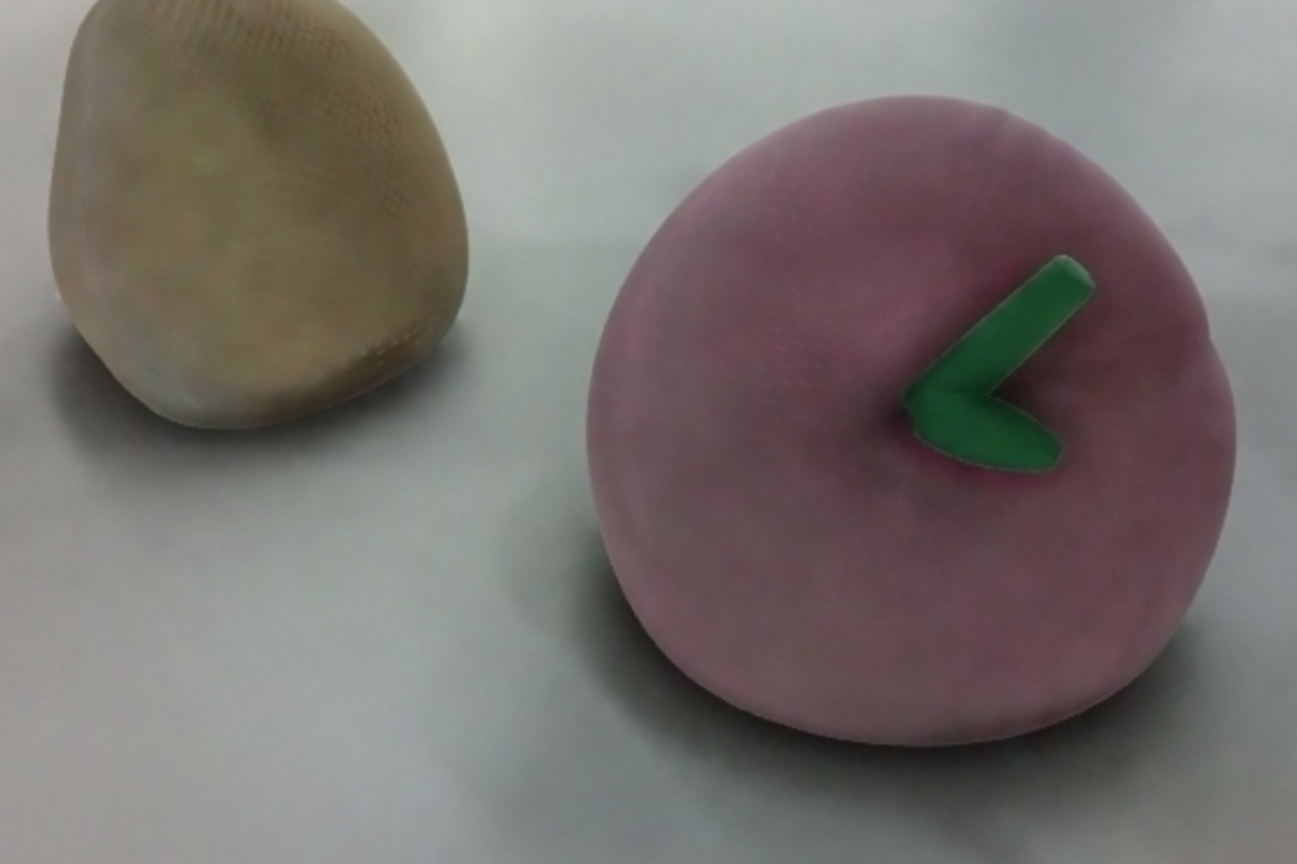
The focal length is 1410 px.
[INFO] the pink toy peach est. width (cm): 6.1
